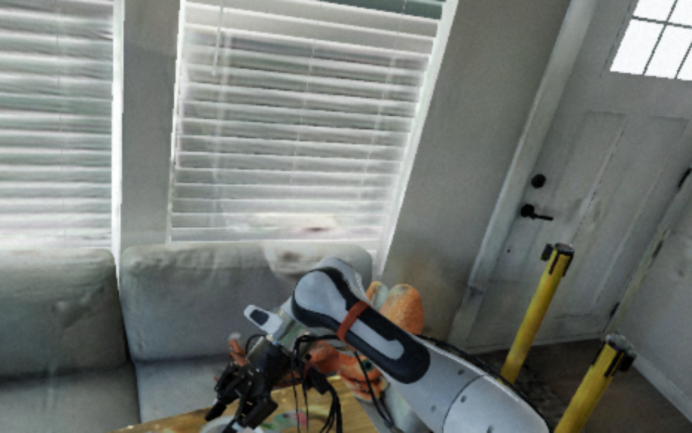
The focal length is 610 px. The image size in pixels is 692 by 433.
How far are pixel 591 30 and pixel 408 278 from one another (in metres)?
1.185

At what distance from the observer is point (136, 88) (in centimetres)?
178.8

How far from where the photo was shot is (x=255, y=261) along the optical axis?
1980 millimetres

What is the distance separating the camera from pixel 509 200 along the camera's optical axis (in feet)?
8.320

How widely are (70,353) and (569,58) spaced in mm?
1986

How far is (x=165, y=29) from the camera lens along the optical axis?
1.735 m

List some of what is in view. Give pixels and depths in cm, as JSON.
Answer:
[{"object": "barrier post", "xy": [573, 421], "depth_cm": 174.8}]

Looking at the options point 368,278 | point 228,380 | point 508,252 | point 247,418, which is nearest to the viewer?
point 247,418

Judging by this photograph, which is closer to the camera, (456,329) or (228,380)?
(228,380)

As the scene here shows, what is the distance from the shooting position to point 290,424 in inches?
47.70

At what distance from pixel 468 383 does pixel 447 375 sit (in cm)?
2.9

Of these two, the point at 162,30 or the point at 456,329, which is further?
the point at 456,329

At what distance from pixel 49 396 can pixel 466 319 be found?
1786mm

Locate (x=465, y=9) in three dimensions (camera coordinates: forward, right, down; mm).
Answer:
(2039, 393, -681)

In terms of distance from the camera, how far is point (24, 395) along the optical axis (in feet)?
5.783

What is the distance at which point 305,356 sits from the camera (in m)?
1.034

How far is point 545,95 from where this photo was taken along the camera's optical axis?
7.614 feet

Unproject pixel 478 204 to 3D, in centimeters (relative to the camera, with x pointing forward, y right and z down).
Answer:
(251.3, 54.6, -4.7)
